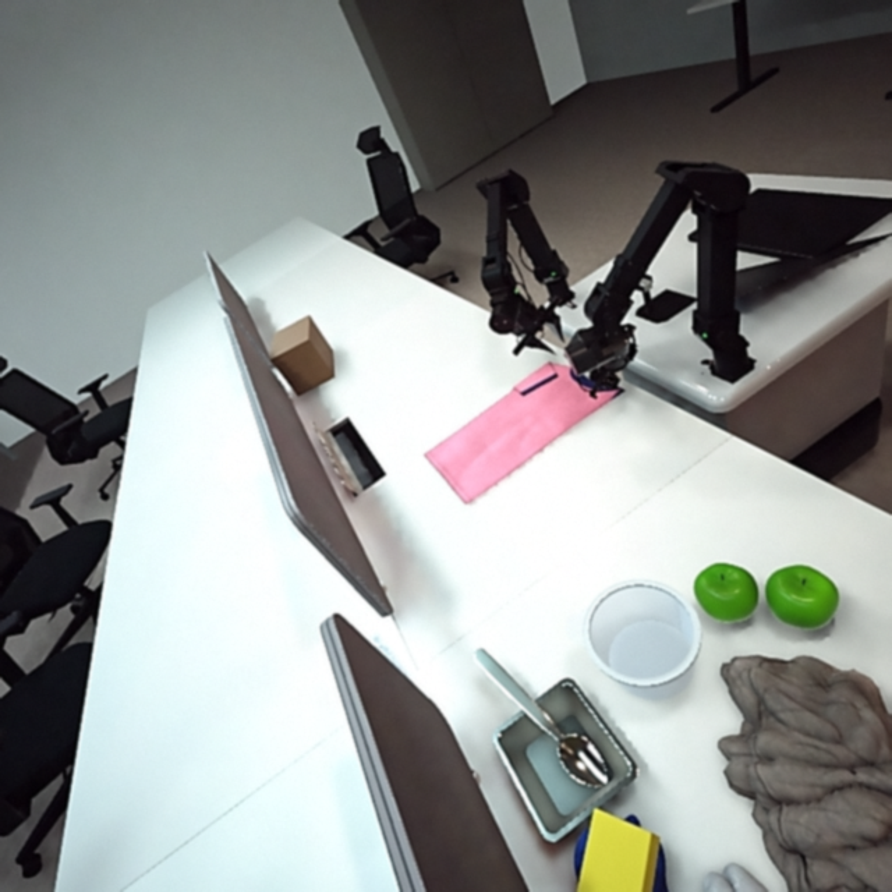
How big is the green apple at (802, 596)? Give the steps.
True size ≈ 8.0 cm
Edge pixels: (802, 564), (802, 628)
Size in the image = 628 − 564 = 64 px
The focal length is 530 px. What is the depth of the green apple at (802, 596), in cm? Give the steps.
Depth = focal length × true size ÷ size in the image = 530 × 8.0 ÷ 64 = 66.2 cm
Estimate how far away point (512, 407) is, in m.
1.296
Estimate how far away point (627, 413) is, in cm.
112.3
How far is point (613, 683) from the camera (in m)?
0.750
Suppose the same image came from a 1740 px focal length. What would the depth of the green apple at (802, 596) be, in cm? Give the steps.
Depth = focal length × true size ÷ size in the image = 1740 × 8.0 ÷ 64 = 217.5 cm
